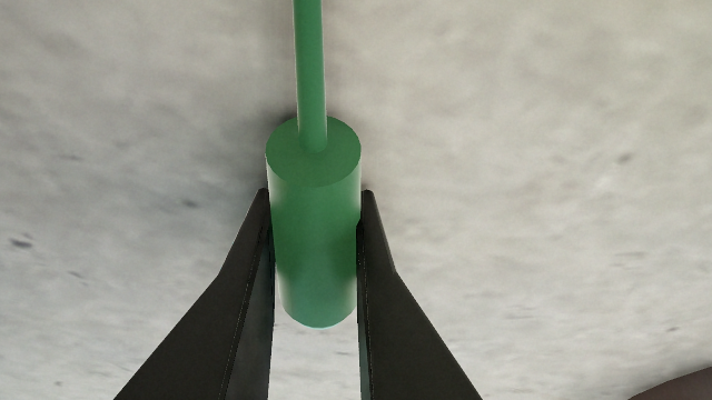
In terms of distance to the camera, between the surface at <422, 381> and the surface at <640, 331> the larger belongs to the surface at <640, 331>.
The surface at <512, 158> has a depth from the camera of 15 cm.
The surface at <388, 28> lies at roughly 12 cm from the camera.
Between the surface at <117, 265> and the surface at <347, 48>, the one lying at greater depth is the surface at <117, 265>.
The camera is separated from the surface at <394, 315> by 13 cm.
